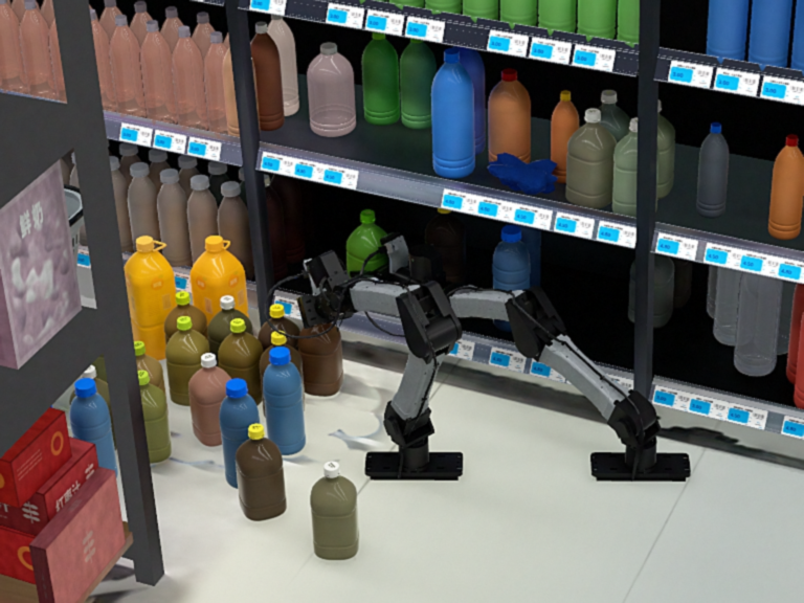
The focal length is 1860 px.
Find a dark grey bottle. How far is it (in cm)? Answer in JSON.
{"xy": [712, 206], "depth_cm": 368.2}
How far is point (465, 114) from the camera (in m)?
3.79
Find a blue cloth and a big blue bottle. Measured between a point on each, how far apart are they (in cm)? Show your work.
Blue cloth: pixel (520, 174), depth: about 377.8 cm
Big blue bottle: pixel (450, 102), depth: about 377.2 cm
Gap in the image plane: about 20.4 cm
Depth gap = 377.8 - 377.2 = 0.6 cm
Distance = sqrt(gap in the image plane^2 + depth gap^2) = sqrt(20.4^2 + 0.6^2) = 20.4 cm
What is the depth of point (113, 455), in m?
3.79
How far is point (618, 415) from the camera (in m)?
3.72
